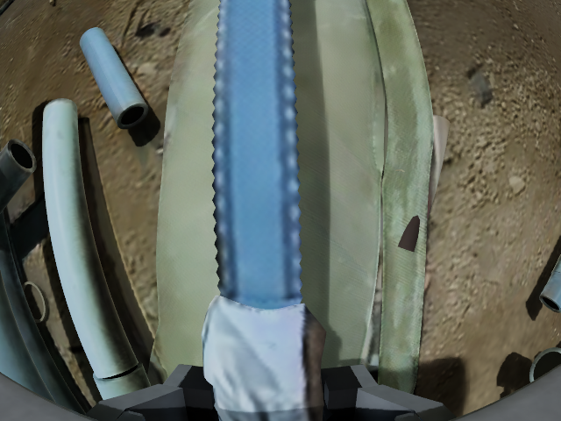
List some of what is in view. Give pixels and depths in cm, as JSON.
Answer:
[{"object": "hand saw", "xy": [260, 327], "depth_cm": 6.6}, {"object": "pale pipe", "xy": [70, 226], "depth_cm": 12.1}]

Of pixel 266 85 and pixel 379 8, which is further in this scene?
pixel 379 8

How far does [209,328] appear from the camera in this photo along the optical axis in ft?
0.224

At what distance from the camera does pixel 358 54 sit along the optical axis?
0.453 ft

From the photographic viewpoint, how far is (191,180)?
5.62 inches

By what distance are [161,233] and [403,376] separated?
0.600ft

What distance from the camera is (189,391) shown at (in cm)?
6.0

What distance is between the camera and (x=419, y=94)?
130 millimetres

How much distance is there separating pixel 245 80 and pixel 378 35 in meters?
0.115

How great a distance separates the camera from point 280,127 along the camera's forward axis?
2.81 inches

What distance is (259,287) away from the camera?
73 millimetres

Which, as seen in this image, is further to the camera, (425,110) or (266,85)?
(425,110)

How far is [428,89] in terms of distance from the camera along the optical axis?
129 mm

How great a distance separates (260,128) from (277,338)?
0.186 feet

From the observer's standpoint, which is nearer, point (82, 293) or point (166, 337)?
point (82, 293)

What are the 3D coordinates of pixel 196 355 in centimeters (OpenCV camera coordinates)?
(-4.9, 8.5, 13.6)

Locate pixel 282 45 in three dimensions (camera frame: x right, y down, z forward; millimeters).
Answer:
(1, -50, 70)

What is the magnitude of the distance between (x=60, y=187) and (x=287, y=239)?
14.5cm
